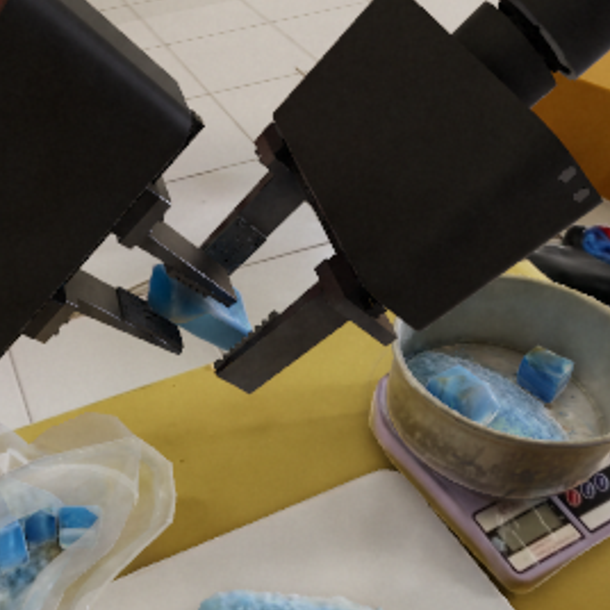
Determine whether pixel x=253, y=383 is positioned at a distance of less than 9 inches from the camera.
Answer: No
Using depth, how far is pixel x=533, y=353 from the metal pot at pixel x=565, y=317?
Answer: Estimated: 1.5 inches.
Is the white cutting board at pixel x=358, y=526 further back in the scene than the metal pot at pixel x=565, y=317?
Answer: No
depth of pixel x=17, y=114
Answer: I'd estimate 8.8 inches.
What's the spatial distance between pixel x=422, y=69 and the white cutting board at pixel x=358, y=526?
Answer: Around 14.7 inches.
